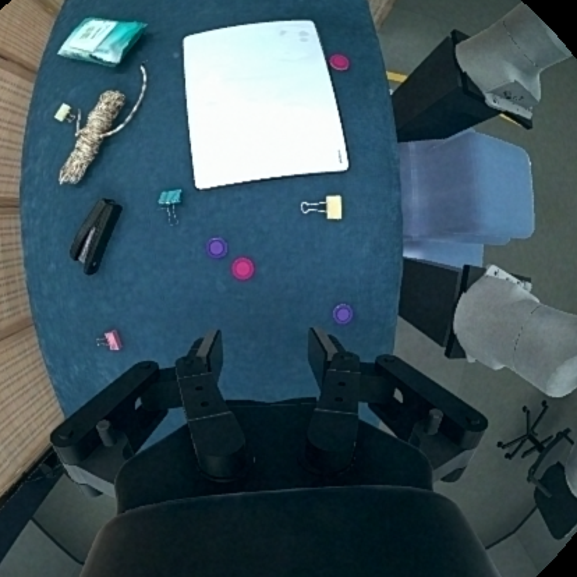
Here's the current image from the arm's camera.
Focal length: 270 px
distance, fingertips to the black stapler @ 91,237:
363 mm
fingertip proximity the white board @ 266,108 or the spot at 188,63:
the white board @ 266,108
the spot at 443,328 forward distance from tips along the gripper's pointing direction:
237 mm
